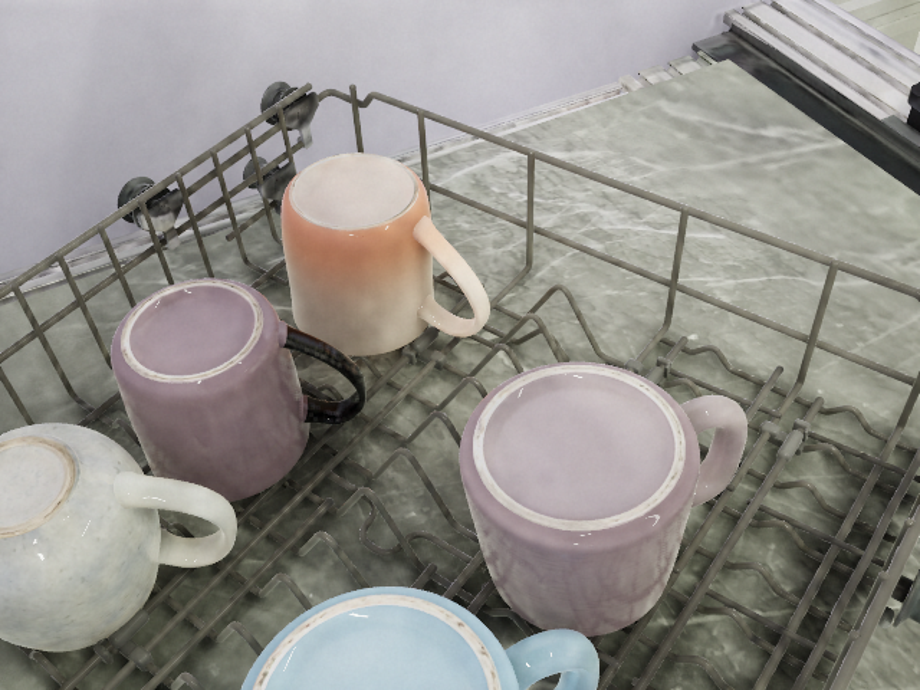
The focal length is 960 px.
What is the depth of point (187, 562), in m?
0.471
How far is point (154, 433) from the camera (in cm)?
47.1
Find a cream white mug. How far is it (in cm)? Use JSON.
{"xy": [84, 555], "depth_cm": 40.7}
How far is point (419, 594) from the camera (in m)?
0.368
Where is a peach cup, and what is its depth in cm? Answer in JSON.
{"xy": [332, 220], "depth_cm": 52.3}
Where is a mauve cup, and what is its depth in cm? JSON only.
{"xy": [557, 479], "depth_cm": 40.3}
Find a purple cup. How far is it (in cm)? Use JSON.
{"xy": [243, 433], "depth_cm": 47.4}
